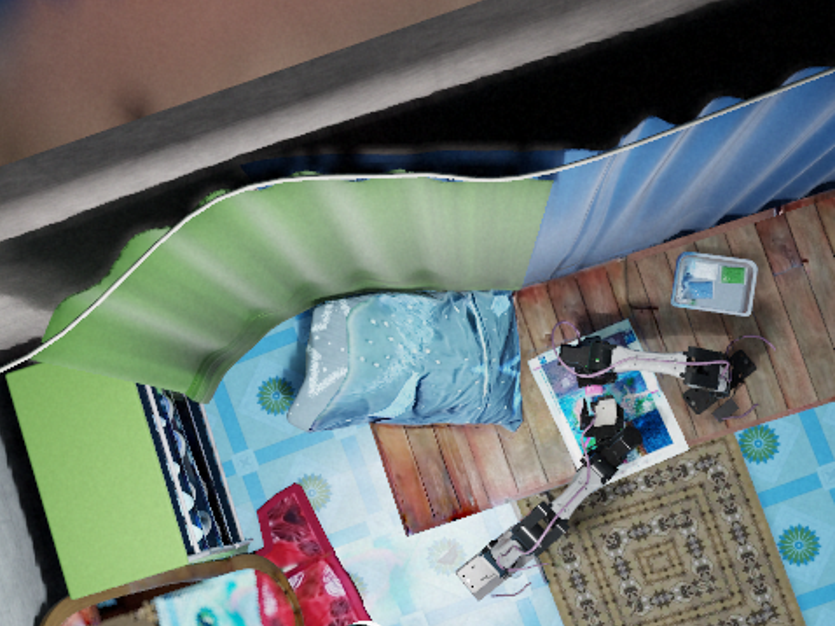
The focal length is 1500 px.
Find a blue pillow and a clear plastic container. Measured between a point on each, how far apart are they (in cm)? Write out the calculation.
Blue pillow: pixel (448, 357), depth ≈ 396.2 cm
Clear plastic container: pixel (741, 299), depth ≈ 399.5 cm
Difference in the image plane ≈ 80.3 cm
Depth difference = 399.5 - 396.2 = 3.3 cm
Straight-line distance = √(difference in the image plane² + depth difference²) = √(80.3² + 3.3²) = 80.4 cm
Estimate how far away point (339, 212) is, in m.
2.84
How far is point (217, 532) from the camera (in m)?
3.95
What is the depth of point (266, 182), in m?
2.45
